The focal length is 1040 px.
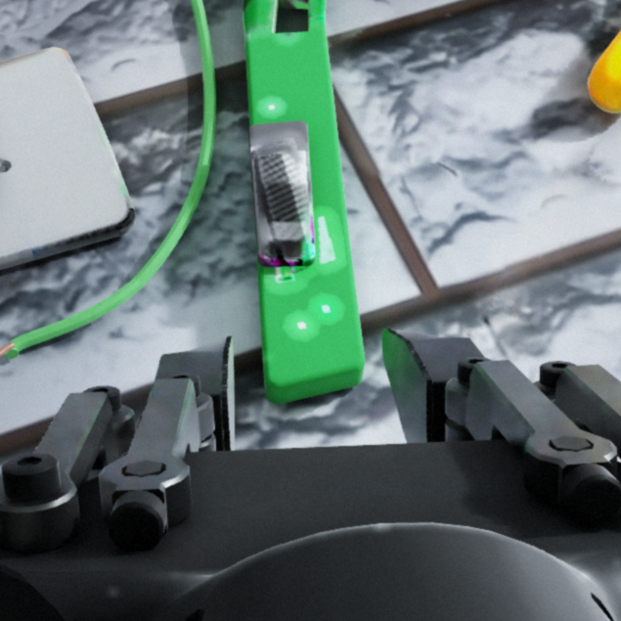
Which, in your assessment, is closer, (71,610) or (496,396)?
(71,610)

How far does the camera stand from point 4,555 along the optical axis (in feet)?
0.380

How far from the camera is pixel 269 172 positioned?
0.269 m

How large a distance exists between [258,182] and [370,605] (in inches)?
7.66

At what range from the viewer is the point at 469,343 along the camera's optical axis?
0.200 m

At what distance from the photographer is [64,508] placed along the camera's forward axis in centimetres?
11.7

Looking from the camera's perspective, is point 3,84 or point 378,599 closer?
point 378,599

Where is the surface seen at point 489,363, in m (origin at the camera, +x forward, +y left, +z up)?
(0.160, -0.027, -0.008)

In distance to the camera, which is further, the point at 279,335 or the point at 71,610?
the point at 279,335

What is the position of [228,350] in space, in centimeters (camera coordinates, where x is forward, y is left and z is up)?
(20.0, 1.6, -0.8)

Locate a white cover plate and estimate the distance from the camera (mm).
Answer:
[76, 168], 281 mm

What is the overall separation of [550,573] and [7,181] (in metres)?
0.220

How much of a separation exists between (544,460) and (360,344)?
4.94 inches

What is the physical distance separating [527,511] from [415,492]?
0.014 meters

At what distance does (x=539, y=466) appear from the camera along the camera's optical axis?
12.5 centimetres

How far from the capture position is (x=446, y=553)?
0.090 meters

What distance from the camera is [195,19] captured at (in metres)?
0.312

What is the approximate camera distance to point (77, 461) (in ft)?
0.426
